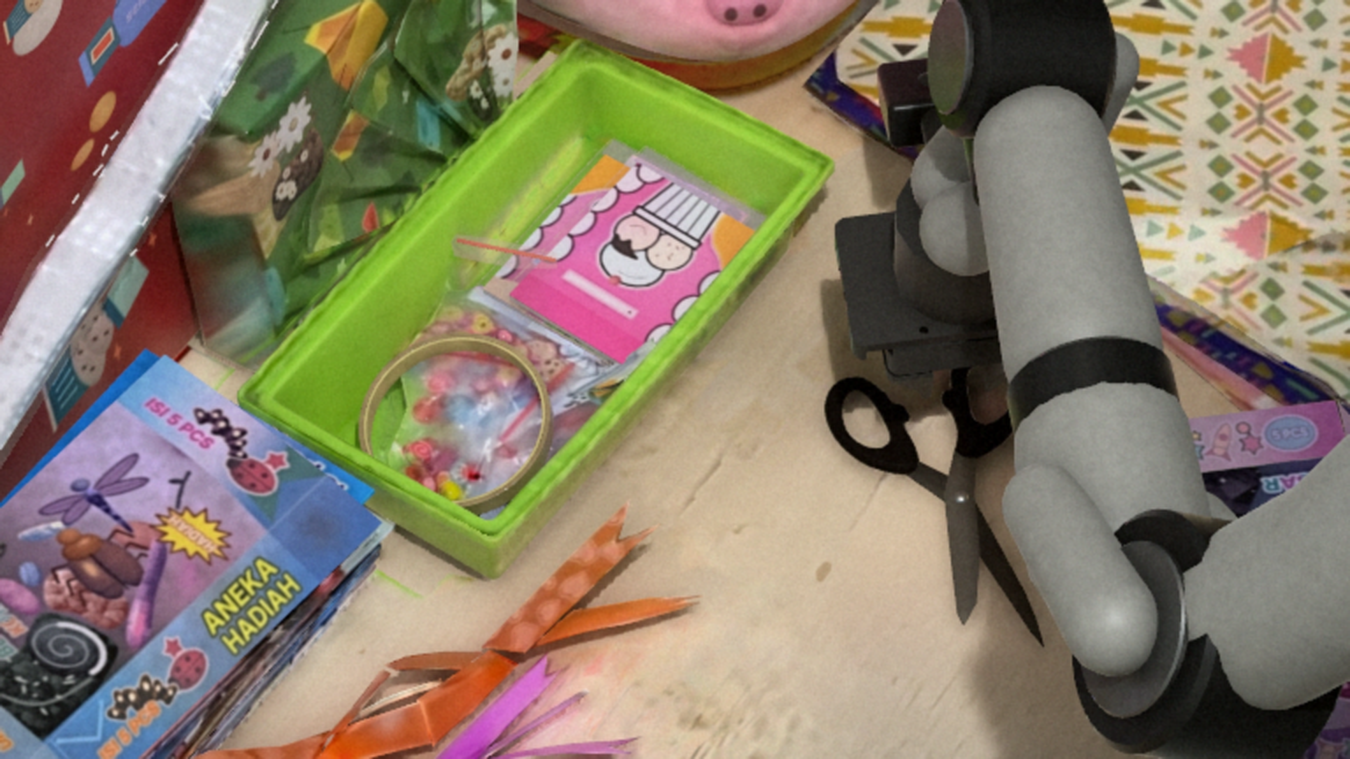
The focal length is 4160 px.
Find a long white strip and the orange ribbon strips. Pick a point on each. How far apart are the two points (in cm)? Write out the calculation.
Long white strip: pixel (192, 92), depth ~ 178.8 cm
Orange ribbon strips: pixel (347, 731), depth ~ 179.3 cm
Gap across the image ~ 28.3 cm
Depth gap = 179.3 - 178.8 = 0.5 cm
Straight-line distance = sqrt(gap across the image**2 + depth gap**2) = sqrt(28.3**2 + 0.5**2) = 28.3 cm
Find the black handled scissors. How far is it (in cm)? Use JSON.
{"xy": [958, 491], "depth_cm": 187.7}
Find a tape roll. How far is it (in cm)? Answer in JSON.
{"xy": [396, 369], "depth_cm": 189.9}
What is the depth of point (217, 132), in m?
1.79
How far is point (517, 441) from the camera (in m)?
1.88
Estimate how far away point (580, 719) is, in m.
1.82
